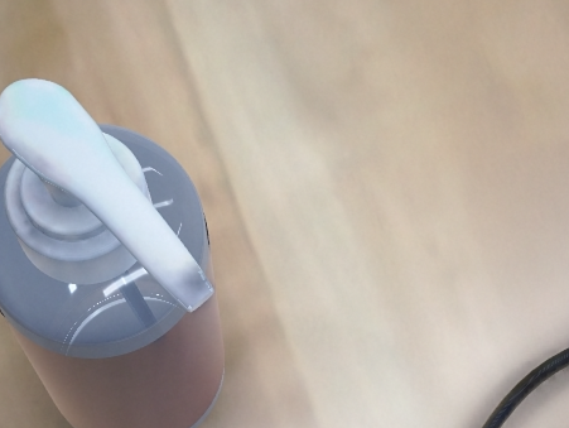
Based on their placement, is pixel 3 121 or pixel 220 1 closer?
pixel 3 121

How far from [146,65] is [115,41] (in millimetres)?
11

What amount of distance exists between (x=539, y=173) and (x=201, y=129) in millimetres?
93

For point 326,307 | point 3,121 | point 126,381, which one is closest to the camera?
point 3,121

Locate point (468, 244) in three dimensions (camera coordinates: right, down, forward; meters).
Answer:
(0.050, 0.008, 0.598)

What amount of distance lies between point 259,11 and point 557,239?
0.339ft

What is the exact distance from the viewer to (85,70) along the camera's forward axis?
2.002ft

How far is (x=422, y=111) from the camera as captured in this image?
0.607m

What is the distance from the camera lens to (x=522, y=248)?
1.960 feet

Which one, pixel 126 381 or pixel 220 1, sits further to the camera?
pixel 220 1

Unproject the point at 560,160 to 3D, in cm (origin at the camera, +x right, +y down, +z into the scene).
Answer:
(7.5, -1.4, 60.3)

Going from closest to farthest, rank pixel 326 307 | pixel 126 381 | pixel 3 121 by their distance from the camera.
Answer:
pixel 3 121
pixel 126 381
pixel 326 307

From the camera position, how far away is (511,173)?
60.3cm

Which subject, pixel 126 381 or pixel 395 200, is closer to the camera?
pixel 126 381

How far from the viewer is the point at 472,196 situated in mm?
601

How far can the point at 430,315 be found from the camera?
23.34 inches

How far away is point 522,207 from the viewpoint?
60.0cm

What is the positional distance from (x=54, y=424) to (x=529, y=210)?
0.140 meters

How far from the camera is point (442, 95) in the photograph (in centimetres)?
60.8

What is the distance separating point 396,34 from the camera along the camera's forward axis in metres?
0.613

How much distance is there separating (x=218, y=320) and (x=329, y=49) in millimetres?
114

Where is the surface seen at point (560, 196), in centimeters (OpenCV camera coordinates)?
(7.5, -0.5, 60.1)

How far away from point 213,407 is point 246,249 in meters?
0.044
